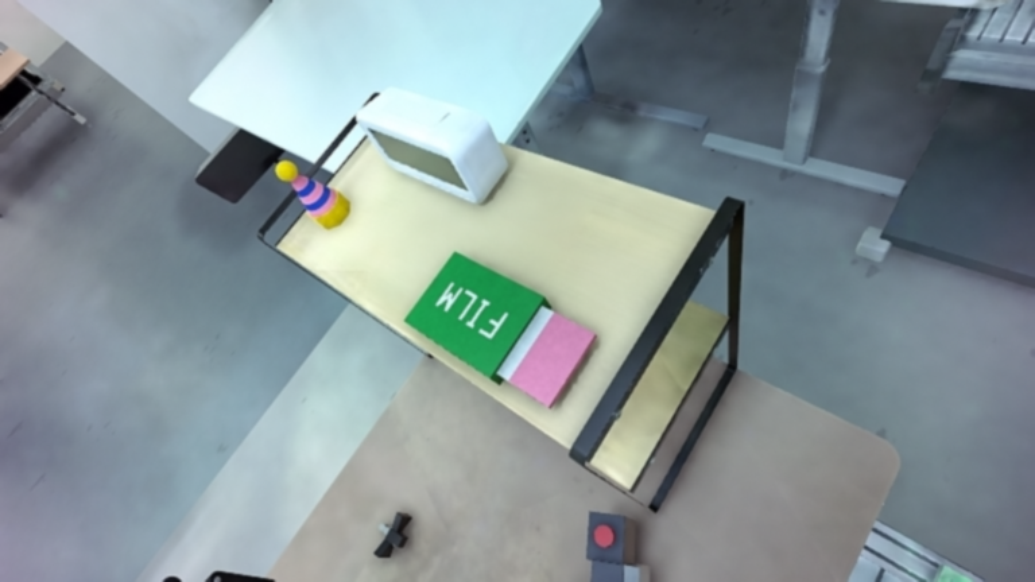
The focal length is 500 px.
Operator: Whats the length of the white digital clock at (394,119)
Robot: Roughly 14.0 cm.
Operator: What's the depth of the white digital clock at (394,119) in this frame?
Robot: 42.0 cm.
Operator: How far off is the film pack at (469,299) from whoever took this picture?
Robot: It's about 37.6 cm away.
